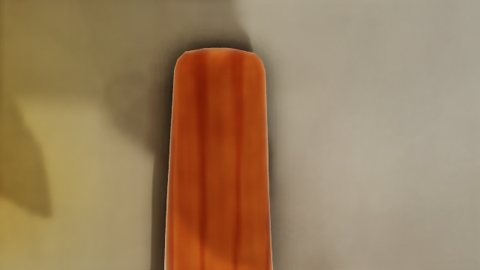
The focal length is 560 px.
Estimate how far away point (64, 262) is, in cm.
12.5
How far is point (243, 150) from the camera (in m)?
0.103
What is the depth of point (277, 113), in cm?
11.4
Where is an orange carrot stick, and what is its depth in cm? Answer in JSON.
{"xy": [202, 139], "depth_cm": 10.2}
